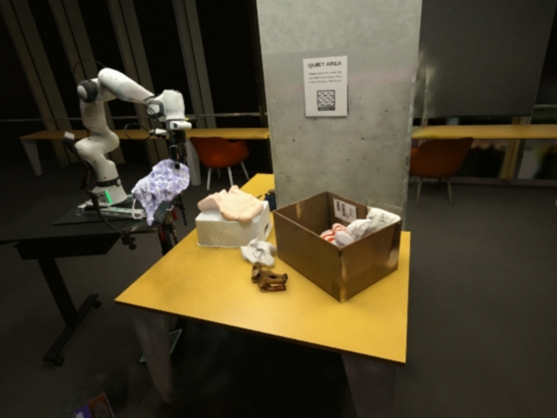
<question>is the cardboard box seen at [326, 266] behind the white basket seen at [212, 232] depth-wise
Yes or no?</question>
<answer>No.</answer>
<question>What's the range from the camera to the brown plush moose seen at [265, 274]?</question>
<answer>About 5.2 ft.</answer>
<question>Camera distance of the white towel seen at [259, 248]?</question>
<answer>That's 5.8 ft.</answer>
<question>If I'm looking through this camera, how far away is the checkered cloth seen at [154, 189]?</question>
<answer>About 4.8 ft from the camera.</answer>
